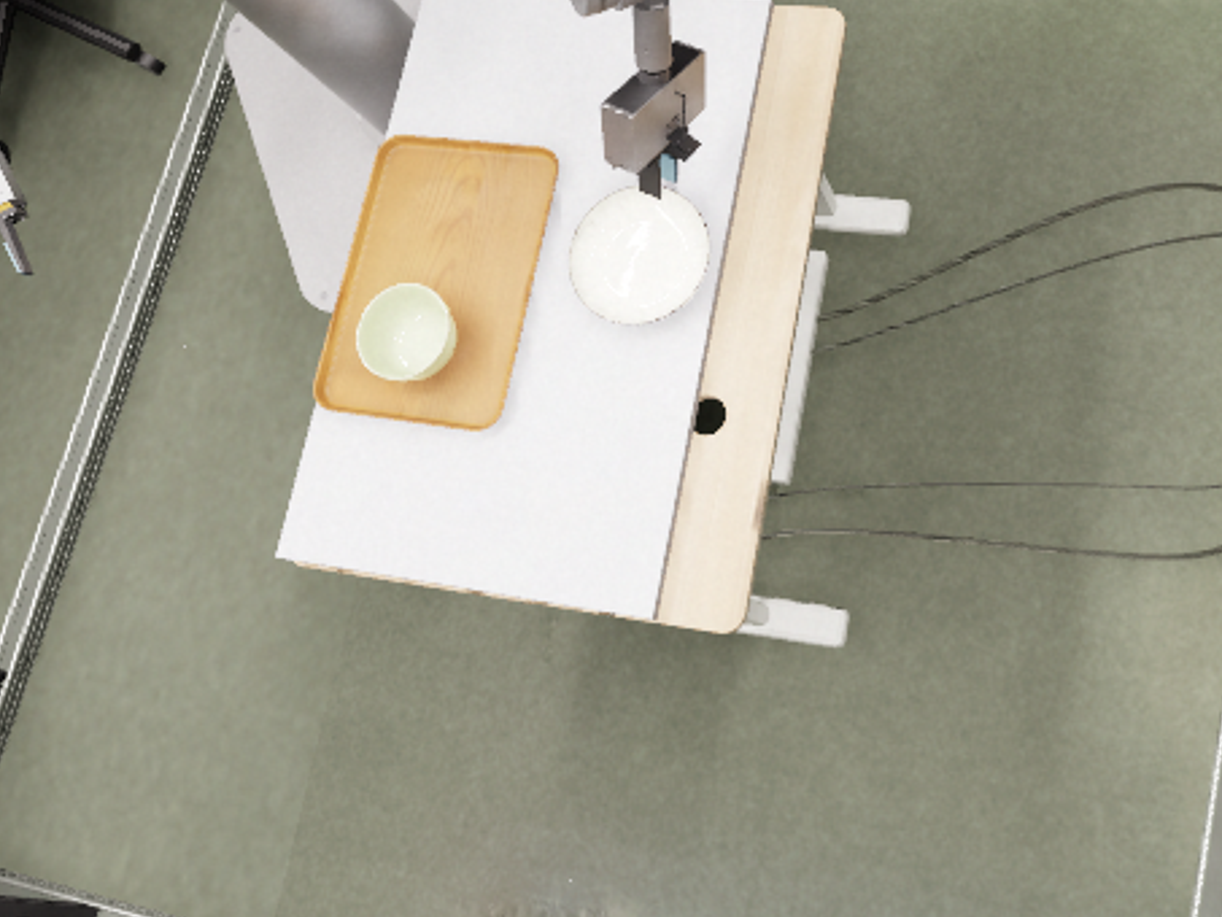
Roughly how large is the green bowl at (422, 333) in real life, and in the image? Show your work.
Actual size ≈ 12.0 cm
Opposite edges: (405, 283), (405, 379)
Size in the image = 379 − 283 = 96 px
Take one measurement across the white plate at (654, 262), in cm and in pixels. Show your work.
Actual size ≈ 17.7 cm
Opposite edges: (569, 256), (708, 256)
Size in the image = 708 − 569 = 139 px
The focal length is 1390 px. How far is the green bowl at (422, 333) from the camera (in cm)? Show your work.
Distance from the camera = focal length × actual size ÷ size in the image = 1390 × 12.0 ÷ 96 = 173.8 cm
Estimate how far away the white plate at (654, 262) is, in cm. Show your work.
Distance from the camera = focal length × actual size ÷ size in the image = 1390 × 17.7 ÷ 139 = 177.0 cm
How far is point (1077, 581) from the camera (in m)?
2.150
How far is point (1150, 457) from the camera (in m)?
2.182
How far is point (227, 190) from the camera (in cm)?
267.3
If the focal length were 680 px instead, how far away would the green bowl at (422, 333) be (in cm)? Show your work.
Distance from the camera = focal length × actual size ÷ size in the image = 680 × 12.0 ÷ 96 = 85.0 cm
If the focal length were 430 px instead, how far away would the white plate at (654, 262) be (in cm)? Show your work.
Distance from the camera = focal length × actual size ÷ size in the image = 430 × 17.7 ÷ 139 = 54.8 cm
